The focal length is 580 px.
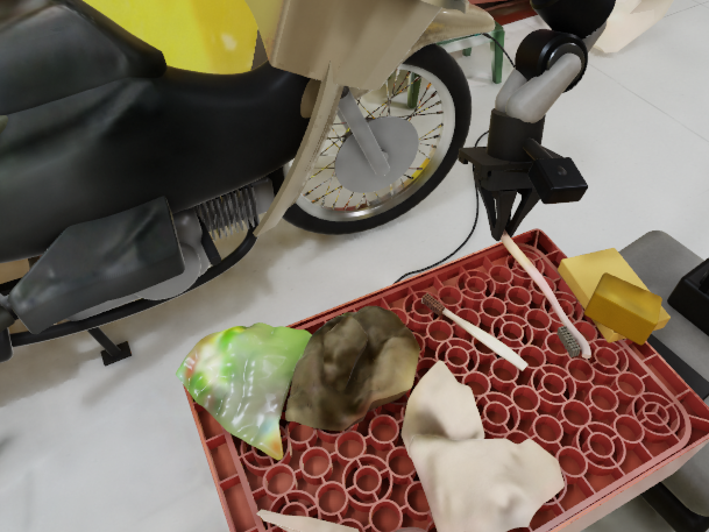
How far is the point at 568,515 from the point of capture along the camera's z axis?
512mm

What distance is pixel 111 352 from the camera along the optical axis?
1329 millimetres

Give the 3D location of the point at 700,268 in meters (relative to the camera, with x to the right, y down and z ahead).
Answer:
(0.690, 0.005, 1.121)

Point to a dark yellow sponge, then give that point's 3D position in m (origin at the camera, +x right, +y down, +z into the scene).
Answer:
(630, 311), at (0.280, 0.046, 0.576)

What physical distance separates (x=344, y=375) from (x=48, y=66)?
0.656 m

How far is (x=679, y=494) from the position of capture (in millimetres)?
978

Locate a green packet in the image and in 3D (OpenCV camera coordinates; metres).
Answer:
(247, 377), at (-0.103, 0.108, 0.570)

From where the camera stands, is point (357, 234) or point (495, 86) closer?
point (357, 234)

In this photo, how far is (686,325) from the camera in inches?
44.74

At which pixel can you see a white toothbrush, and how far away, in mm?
[430,302], 643 mm

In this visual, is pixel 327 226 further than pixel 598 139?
No

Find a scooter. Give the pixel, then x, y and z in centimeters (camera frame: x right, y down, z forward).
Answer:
(178, 158), at (-32.0, -19.7, 107.0)

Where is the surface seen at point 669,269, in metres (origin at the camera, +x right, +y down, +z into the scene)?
(0.688, 0.008, 1.228)

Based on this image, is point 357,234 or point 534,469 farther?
point 357,234

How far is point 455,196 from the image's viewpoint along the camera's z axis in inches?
65.87

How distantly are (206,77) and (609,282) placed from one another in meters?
0.827

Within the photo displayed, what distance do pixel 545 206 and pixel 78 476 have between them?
4.332ft

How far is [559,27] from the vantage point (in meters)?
0.552

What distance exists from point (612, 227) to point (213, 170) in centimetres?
109.8

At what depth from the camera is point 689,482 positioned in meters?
0.957

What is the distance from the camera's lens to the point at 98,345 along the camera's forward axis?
1371 millimetres

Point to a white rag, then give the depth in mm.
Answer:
(461, 467), 518 mm

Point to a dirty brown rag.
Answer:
[349,346]
